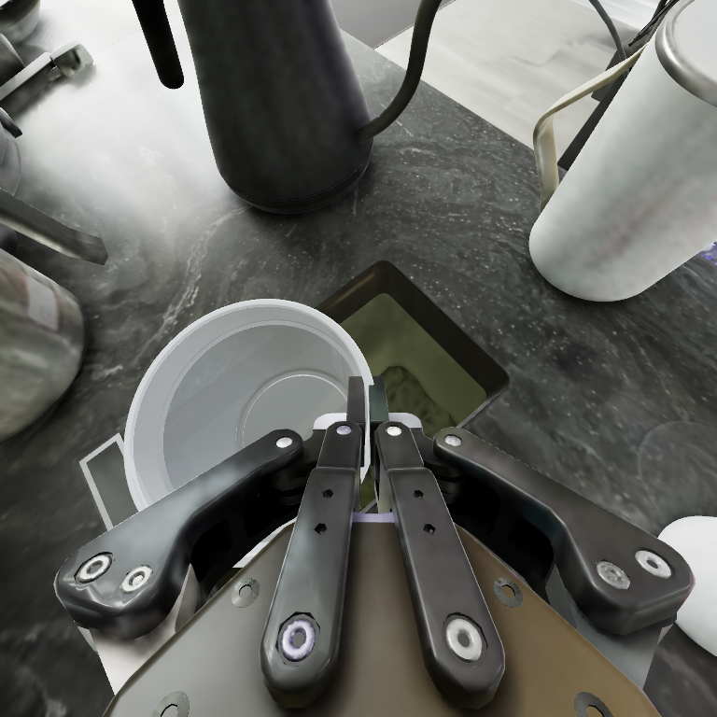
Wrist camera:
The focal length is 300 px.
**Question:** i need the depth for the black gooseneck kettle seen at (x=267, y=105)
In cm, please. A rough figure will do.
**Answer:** 21

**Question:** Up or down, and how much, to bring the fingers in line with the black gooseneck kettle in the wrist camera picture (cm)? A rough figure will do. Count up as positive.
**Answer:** +15

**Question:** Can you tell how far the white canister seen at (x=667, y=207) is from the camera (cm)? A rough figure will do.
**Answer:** 15

